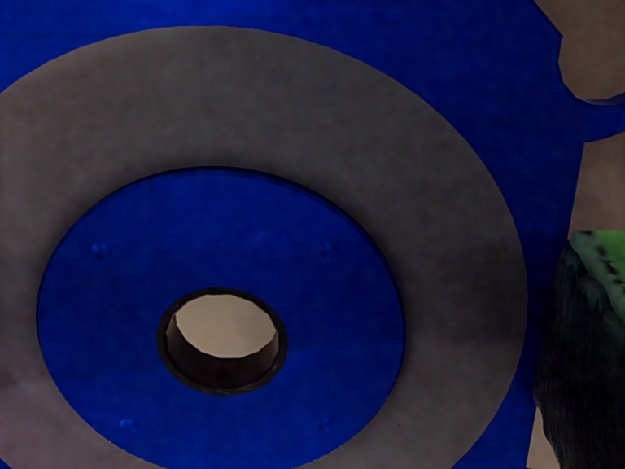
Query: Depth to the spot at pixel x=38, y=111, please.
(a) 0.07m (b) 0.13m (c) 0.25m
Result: (a) 0.07m
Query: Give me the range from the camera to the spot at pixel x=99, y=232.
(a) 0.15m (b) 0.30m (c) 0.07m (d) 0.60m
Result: (c) 0.07m
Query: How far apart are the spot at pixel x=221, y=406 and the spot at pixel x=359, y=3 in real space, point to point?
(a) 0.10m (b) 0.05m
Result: (b) 0.05m
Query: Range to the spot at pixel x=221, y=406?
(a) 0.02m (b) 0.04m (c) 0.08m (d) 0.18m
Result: (c) 0.08m
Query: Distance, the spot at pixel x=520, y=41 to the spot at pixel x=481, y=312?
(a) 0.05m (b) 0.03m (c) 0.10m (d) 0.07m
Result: (b) 0.03m
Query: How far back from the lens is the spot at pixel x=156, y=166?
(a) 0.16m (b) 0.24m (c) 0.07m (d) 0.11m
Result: (c) 0.07m
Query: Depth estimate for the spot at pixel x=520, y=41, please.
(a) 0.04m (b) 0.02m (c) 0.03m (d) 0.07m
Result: (d) 0.07m
